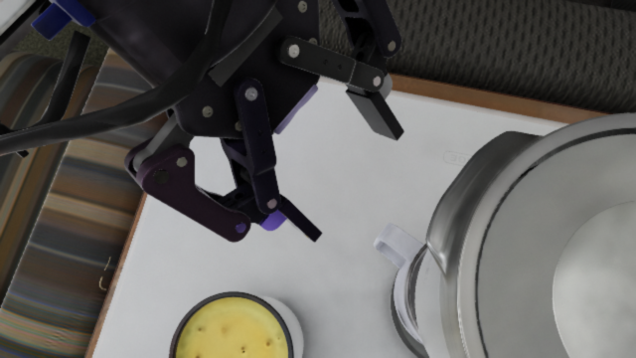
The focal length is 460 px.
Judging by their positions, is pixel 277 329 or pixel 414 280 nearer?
pixel 277 329

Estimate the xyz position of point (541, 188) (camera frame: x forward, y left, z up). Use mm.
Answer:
(133, -65, -3)

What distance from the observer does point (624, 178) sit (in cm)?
13.2

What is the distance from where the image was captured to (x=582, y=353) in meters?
0.12

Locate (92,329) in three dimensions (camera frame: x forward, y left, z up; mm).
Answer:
(503, 248, -166)

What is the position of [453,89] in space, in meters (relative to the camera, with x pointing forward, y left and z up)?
(0.517, -0.154, 0.101)

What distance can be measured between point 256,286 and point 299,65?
0.28m

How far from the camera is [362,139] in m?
0.46

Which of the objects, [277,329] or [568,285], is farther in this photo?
[277,329]

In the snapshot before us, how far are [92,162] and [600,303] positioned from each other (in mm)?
535

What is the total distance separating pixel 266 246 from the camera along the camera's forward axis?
0.44m

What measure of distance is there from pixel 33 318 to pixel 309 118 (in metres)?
0.37

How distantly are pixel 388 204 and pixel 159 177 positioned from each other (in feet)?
0.97

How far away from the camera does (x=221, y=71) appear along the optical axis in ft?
0.60

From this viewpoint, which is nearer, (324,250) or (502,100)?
(324,250)

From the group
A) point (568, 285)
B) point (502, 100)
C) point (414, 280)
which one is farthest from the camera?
point (502, 100)

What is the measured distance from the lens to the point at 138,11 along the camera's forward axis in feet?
0.47

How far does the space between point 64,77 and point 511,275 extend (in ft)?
0.52

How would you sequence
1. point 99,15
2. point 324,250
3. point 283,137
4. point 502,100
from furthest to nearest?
point 502,100, point 283,137, point 324,250, point 99,15

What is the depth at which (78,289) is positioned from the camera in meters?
0.50

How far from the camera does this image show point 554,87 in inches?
20.91

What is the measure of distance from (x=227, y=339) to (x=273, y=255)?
4.61 inches

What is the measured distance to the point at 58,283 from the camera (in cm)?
50.0
